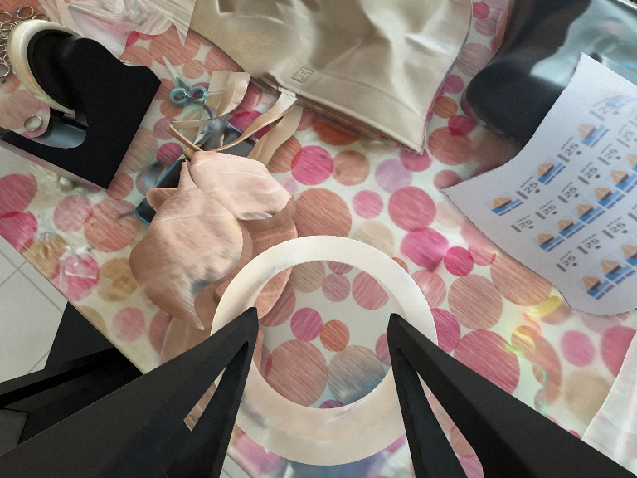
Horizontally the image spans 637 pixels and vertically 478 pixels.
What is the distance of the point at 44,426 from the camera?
1.296 feet

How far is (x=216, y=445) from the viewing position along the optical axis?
7.4cm

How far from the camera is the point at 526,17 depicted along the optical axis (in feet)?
0.995

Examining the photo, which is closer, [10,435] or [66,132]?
[66,132]

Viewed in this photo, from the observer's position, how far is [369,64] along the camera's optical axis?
28.5 centimetres

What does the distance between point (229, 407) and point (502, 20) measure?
54.1cm

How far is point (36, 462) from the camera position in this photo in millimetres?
35

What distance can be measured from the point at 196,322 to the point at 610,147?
472mm

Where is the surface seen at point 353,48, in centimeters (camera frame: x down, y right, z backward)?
(-26.0, 4.8, -30.3)

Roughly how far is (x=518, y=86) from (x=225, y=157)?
35.4cm

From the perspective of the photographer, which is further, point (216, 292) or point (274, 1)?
point (274, 1)

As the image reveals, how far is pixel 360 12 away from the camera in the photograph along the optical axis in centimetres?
28.8

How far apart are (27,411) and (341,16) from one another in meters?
0.786

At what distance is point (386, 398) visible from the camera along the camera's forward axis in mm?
102

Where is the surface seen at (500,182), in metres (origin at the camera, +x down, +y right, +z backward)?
(-0.069, 0.226, -0.275)

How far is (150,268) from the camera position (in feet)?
0.547

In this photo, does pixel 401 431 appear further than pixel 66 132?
No

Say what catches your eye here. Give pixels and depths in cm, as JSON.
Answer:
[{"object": "beige tote bag", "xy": [336, 43], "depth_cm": 31.1}, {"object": "teal scissors", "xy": [175, 75], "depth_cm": 31.7}, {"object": "black tape dispenser", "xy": [91, 132], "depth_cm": 25.5}]
